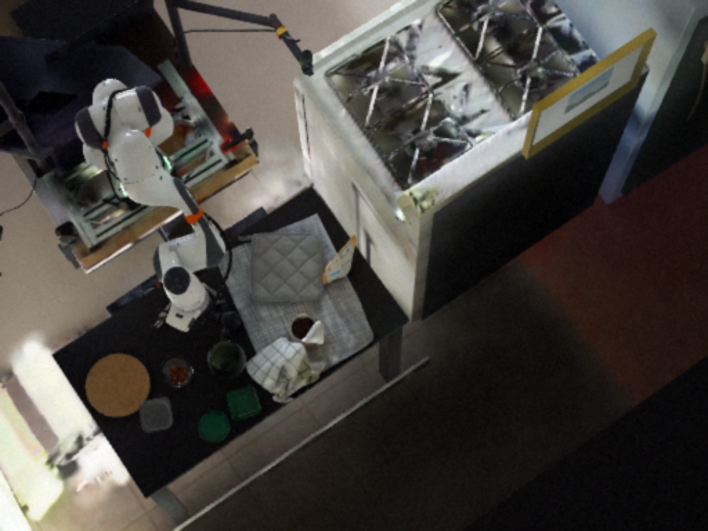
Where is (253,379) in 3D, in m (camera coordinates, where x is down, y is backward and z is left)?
(0.323, -4.342, 0.284)

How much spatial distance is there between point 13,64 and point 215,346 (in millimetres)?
1043

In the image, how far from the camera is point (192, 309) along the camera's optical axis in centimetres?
396.2

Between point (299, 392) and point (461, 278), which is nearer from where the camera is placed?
point (299, 392)

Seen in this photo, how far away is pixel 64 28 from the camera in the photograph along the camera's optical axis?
4687mm

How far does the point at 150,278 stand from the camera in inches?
200.86

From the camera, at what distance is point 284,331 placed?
14.449 feet

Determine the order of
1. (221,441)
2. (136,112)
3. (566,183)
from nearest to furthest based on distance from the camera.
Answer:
(136,112), (221,441), (566,183)

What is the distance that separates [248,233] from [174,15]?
26.07 inches

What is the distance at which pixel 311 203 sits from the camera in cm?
451.6

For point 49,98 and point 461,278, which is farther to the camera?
point 461,278

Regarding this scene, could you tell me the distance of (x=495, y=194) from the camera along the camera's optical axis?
14.095 ft

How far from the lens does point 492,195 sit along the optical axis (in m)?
4.290

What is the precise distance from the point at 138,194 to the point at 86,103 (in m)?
0.769

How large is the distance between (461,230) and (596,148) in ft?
1.699

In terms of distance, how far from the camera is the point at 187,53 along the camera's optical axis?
179.32 inches

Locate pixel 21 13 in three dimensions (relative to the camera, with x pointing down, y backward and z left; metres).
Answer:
(-0.774, -4.704, 1.020)

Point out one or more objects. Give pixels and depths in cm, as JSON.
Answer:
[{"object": "small clear plastic tub", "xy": [150, 411], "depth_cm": 434.0}, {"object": "checked white towel", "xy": [274, 374], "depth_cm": 431.4}, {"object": "snack bag", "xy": [342, 257], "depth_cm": 432.3}, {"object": "round cork board", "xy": [130, 386], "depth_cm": 435.4}, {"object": "grey quilted pot holder", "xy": [282, 256], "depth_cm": 445.9}, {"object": "open can", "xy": [318, 335], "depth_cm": 433.0}]
